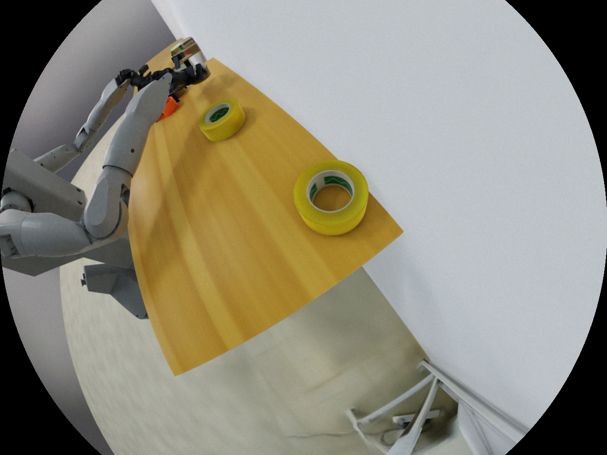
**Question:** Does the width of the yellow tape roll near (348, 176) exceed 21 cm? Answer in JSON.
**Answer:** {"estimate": false}

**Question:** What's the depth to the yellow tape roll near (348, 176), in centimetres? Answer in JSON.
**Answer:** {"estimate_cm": 35.1}

